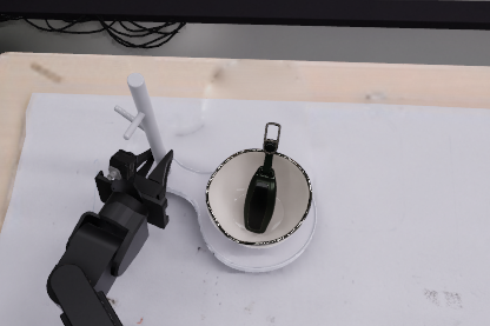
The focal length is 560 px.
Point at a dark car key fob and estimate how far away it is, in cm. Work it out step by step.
Pixel: (257, 200)
Edges: (253, 232), (276, 122)
Size in pixels = √((276 − 253)² + (232 − 122)²) = 112 px
Actual size ≈ 15.6 cm
Distance = focal length × actual size ÷ size in pixels = 560 × 15.6 ÷ 112 = 78.0 cm
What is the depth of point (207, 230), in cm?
79.6
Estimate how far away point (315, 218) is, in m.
0.790
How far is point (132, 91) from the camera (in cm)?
60.6
